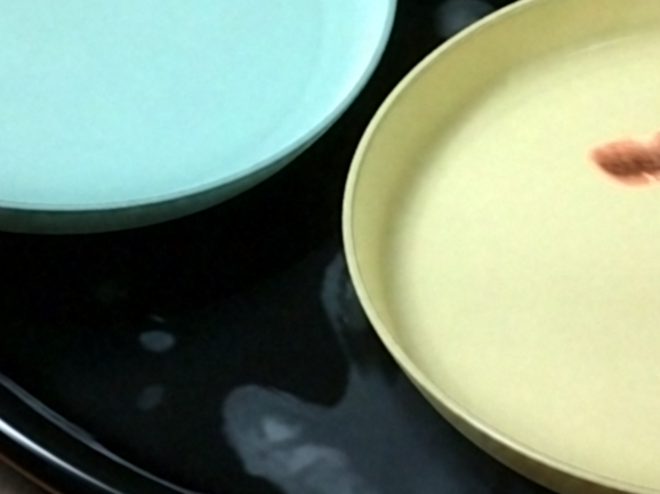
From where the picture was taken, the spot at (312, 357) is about five hundred forty-five millimetres away.
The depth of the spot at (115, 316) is five hundred fifty-three millimetres.
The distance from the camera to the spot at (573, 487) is four hundred eighty-six millimetres.
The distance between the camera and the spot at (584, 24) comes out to six hundred four millimetres.
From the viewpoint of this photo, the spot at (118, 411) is five hundred thirty-five millimetres away.
